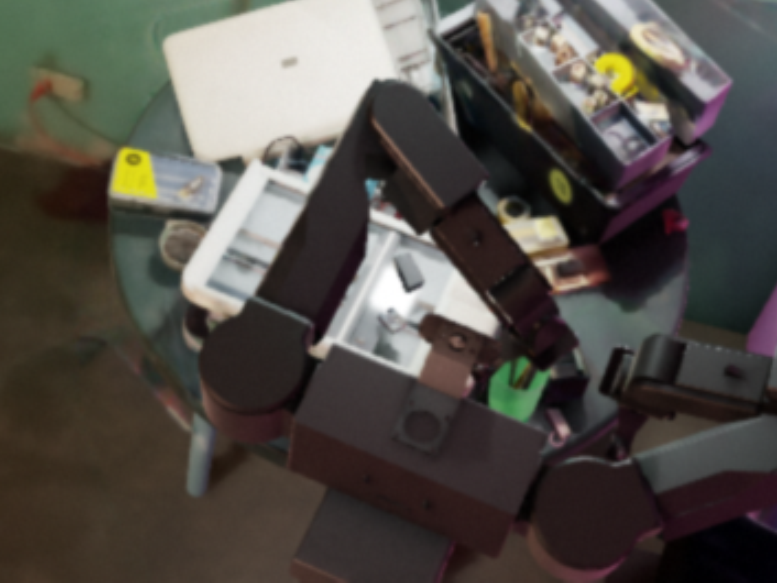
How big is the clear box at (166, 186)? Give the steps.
True span ≈ 16.4 cm
Opposite edges: (110, 175), (217, 197)
Span in the image = sqrt((217 - 110)^2 + (197 - 175)^2) = 109 px
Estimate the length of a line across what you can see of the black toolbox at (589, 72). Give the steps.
True span ≈ 34.0 cm
Opposite edges: (504, 157), (657, 6)
Span in the image = sqrt((657 - 504)^2 + (157 - 6)^2) = 215 px
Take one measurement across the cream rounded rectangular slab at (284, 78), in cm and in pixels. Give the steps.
True span ≈ 34.6 cm
Opposite edges: (180, 108), (387, 49)
Span in the image = sqrt((387 - 180)^2 + (108 - 49)^2) = 215 px
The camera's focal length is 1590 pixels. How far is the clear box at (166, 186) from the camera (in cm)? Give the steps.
Depth = focal length * true span / span in the image = 1590 * 16.4 / 109 = 239.2 cm
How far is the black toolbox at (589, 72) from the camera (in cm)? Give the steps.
Depth = focal length * true span / span in the image = 1590 * 34.0 / 215 = 251.4 cm
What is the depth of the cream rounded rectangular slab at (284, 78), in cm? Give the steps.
Depth = focal length * true span / span in the image = 1590 * 34.6 / 215 = 255.9 cm
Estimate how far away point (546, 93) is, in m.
2.460
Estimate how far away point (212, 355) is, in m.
1.740
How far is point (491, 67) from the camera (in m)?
2.524
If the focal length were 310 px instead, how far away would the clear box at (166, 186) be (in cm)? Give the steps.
Depth = focal length * true span / span in the image = 310 * 16.4 / 109 = 46.6 cm
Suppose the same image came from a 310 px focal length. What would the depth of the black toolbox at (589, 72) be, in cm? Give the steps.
Depth = focal length * true span / span in the image = 310 * 34.0 / 215 = 49.0 cm
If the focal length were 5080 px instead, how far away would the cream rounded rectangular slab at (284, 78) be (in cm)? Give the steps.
Depth = focal length * true span / span in the image = 5080 * 34.6 / 215 = 817.5 cm
